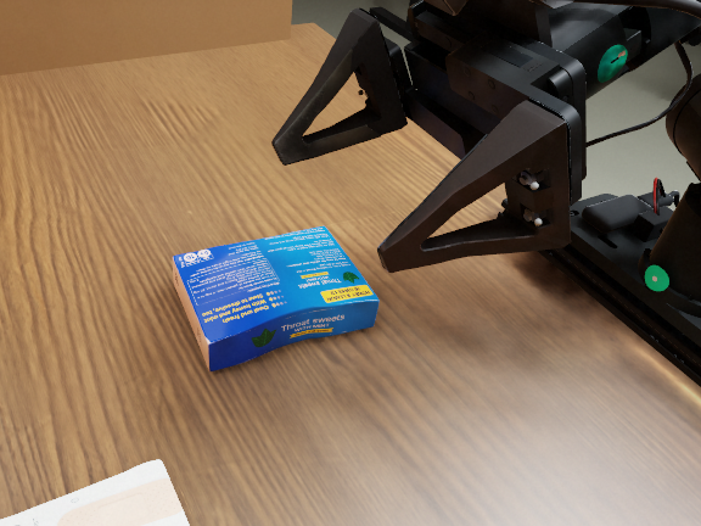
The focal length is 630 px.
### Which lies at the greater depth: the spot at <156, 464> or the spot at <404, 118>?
the spot at <404, 118>

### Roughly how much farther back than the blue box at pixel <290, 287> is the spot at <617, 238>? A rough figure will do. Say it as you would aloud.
seven centimetres

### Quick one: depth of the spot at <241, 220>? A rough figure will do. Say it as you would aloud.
forty-eight centimetres

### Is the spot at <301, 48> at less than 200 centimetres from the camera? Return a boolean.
true

